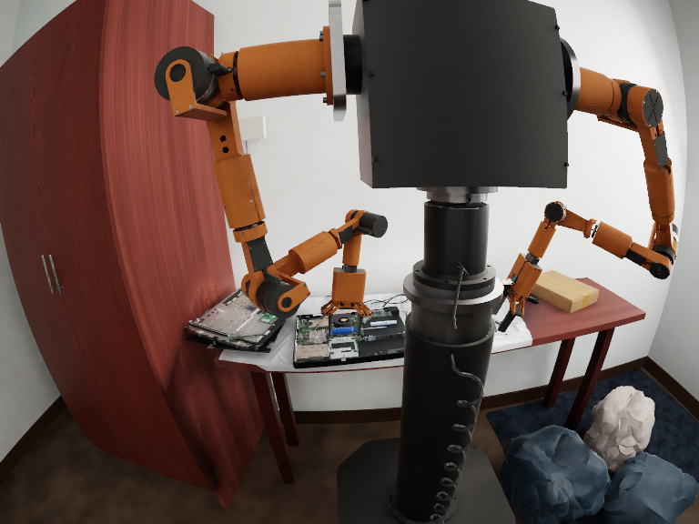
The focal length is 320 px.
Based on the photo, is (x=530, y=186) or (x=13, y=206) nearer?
(x=530, y=186)

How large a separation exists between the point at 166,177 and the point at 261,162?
395mm

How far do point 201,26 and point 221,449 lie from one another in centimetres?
158.5

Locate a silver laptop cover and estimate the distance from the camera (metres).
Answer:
(223, 313), 0.977 metres

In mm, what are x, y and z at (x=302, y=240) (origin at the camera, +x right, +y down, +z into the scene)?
(-178, -81, 1222)

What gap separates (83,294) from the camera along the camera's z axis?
2.584 ft

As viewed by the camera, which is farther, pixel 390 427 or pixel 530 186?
pixel 390 427

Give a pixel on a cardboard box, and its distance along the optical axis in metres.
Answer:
(568, 295), 0.974 metres

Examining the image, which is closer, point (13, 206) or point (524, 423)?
point (13, 206)

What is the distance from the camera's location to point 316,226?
120.6cm

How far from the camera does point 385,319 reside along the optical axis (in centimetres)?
102.8

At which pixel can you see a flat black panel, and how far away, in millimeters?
(219, 343), 882 millimeters

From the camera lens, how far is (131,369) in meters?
0.853

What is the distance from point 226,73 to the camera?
352 millimetres

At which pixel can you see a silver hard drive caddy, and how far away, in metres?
(337,348), 0.850 metres

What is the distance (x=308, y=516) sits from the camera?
3.249 ft

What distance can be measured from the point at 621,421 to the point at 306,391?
142.5 centimetres

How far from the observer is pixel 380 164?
0.354m

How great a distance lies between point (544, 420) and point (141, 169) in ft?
6.494

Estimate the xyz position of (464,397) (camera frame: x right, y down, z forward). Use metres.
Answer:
(0.192, 0.225, 0.485)

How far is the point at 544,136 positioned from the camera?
349 millimetres
